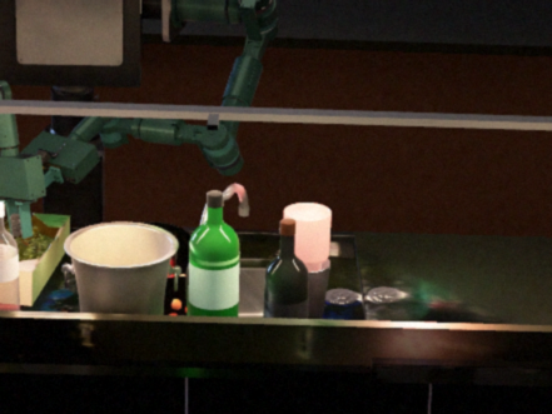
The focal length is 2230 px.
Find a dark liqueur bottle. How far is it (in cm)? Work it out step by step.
Location: (281, 269)
Edge pixels: (266, 267), (307, 269)
Apparent size = √((307 − 266)² + (269 − 267)²) = 41 px
Real size ≈ 8.2 cm
Depth = focal length × real size / apparent size = 2230 × 8.2 / 41 = 446.0 cm
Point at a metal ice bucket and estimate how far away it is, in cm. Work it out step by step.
Location: (103, 268)
Edge pixels: (61, 266), (181, 269)
Apparent size = √((181 − 61)² + (269 − 266)²) = 120 px
Real size ≈ 23.9 cm
Depth = focal length × real size / apparent size = 2230 × 23.9 / 120 = 444.1 cm
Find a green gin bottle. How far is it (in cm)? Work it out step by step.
Location: (214, 233)
Edge pixels: (189, 262), (239, 262)
Apparent size = 239 − 189 = 50 px
Real size ≈ 9.8 cm
Depth = focal length × real size / apparent size = 2230 × 9.8 / 50 = 437.1 cm
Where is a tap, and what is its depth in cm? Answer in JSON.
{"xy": [227, 190], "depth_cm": 457.0}
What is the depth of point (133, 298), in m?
4.391
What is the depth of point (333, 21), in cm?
615.1
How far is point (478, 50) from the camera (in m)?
6.034
